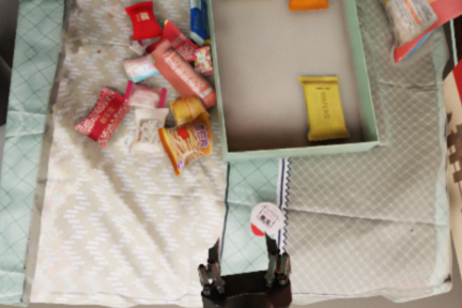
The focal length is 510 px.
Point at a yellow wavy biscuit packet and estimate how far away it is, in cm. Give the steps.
Position in the image: (324, 109)
Opposite edges: (307, 110), (341, 104)
Size in pixels = √((341 − 307)² + (110 − 104)²) = 35 px
Real size ≈ 5.4 cm
Depth = focal length × real size ÷ size in pixels = 510 × 5.4 ÷ 35 = 78.7 cm
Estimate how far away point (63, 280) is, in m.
0.69
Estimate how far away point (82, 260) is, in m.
0.70
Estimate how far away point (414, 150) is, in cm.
79.0
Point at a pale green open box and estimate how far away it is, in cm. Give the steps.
Position in the image: (248, 99)
Opposite edges: (211, 47), (360, 32)
Size in pixels = √((360 − 211)² + (47 − 32)²) = 150 px
Real size ≈ 23.0 cm
Depth = focal length × real size ÷ size in pixels = 510 × 23.0 ÷ 150 = 78.2 cm
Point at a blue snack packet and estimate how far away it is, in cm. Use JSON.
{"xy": [196, 12], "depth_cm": 76.8}
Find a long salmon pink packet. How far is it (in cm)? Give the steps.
Position in the image: (200, 87)
Opposite edges: (155, 49), (210, 106)
Size in pixels = √((210 − 155)² + (106 − 49)²) = 79 px
Real size ≈ 11.5 cm
Depth = focal length × real size ÷ size in pixels = 510 × 11.5 ÷ 79 = 74.2 cm
